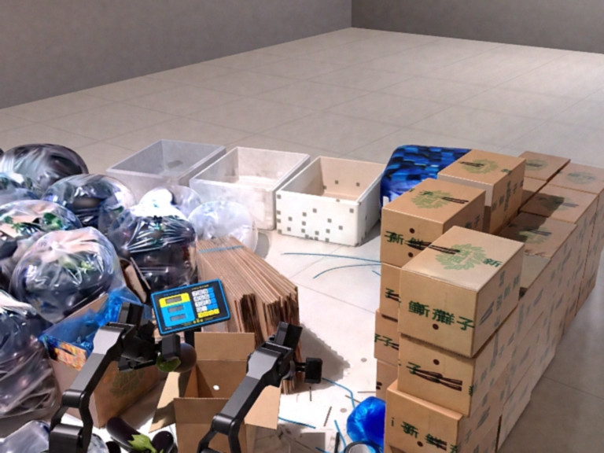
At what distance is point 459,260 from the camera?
5.688 feet

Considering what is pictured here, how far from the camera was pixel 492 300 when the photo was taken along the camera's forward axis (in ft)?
5.58

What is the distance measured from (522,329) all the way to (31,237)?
186.2cm

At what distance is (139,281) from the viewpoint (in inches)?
113.35

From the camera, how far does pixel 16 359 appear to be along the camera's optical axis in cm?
218.5

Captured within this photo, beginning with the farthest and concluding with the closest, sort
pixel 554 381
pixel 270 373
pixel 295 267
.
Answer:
pixel 295 267
pixel 554 381
pixel 270 373

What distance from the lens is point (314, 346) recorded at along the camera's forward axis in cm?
268.5

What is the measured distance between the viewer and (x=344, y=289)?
307.8 centimetres

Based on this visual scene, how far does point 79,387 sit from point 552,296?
1.53 m

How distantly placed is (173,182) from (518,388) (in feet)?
7.15

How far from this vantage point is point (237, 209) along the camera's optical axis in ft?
10.79

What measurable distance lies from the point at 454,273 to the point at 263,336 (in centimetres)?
87.1

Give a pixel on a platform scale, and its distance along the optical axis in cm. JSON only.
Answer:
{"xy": [169, 316], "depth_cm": 226.5}

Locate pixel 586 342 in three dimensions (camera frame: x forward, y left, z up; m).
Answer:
(2.690, -1.091, -0.445)

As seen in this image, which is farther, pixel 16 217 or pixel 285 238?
pixel 285 238

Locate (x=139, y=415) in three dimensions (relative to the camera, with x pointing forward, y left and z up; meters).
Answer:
(2.330, 0.540, -0.629)

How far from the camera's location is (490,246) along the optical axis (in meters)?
1.80

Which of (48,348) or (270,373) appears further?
(48,348)
